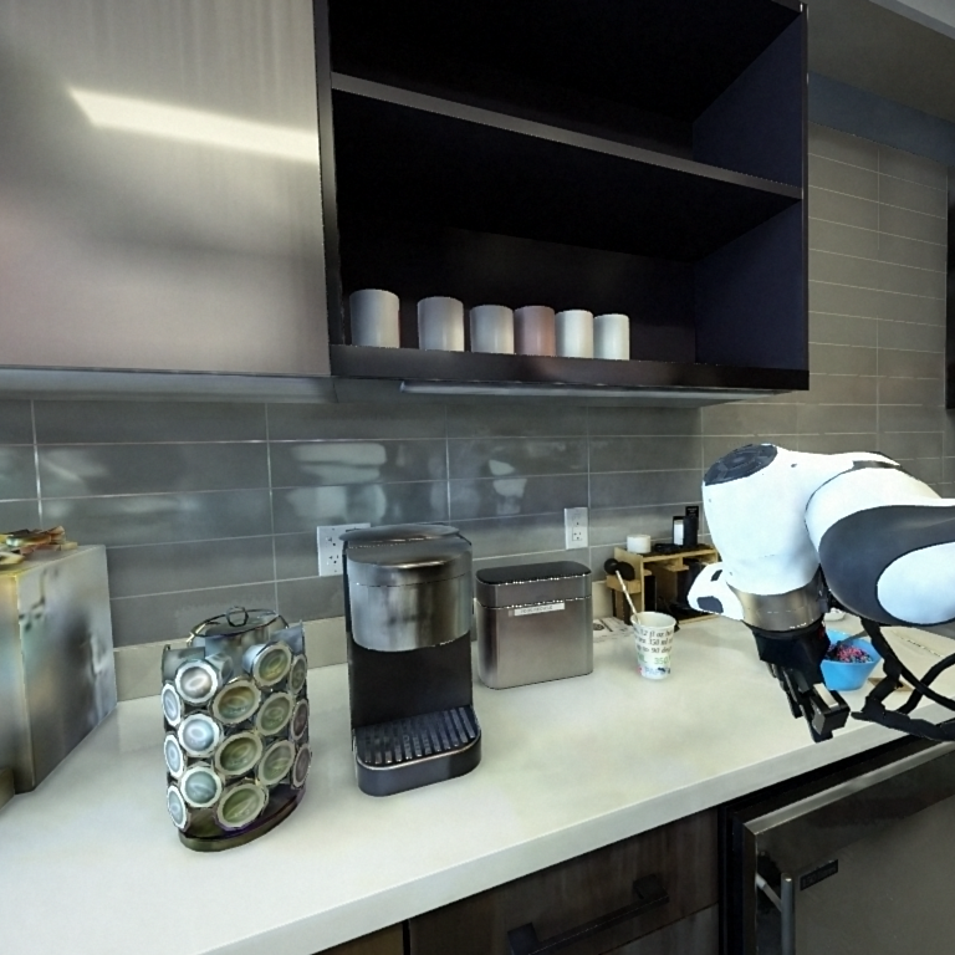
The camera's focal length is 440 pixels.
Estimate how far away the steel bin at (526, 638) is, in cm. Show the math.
Real size ≈ 24.0 cm
Opposite edges: (533, 563), (537, 683)
Size in pixels = √((537 - 533)² + (683 - 563)²) = 120 px
Distance from the camera = focal length × real size / size in pixels = 440 × 24.0 / 120 = 88.0 cm
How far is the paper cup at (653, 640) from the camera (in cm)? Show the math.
Real size ≈ 13.4 cm
Opposite edges: (653, 611), (653, 678)
Size in pixels = 678 - 611 = 67 px
Distance from the camera = focal length × real size / size in pixels = 440 × 13.4 / 67 = 88.0 cm
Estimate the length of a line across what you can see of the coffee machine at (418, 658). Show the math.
Real size ≈ 19.7 cm
Opposite edges: (348, 663), (471, 655)
Size in pixels = √((471 - 348)² + (663 - 655)²) = 123 px
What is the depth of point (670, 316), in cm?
127.5
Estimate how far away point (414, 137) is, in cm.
76.1
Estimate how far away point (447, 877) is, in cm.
49.6
